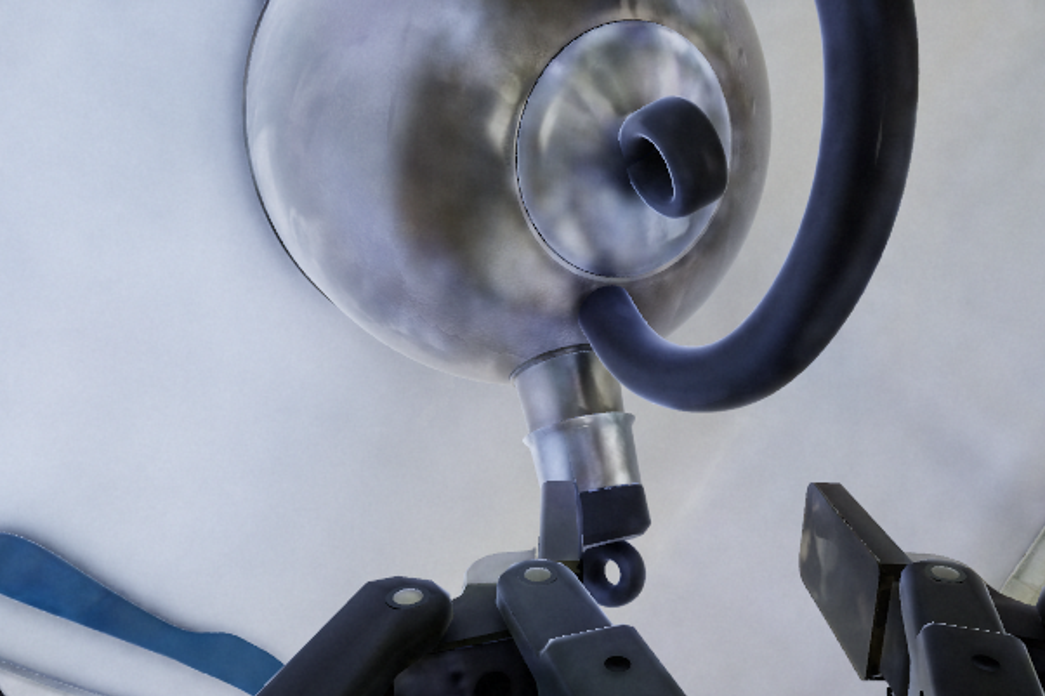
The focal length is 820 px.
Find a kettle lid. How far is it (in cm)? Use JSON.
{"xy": [663, 120], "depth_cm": 21.8}
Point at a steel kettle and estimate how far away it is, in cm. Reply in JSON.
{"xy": [375, 207], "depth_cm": 24.2}
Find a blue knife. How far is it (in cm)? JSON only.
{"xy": [28, 578], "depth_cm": 32.0}
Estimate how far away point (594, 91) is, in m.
0.231
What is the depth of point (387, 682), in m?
0.101
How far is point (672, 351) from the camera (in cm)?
22.5
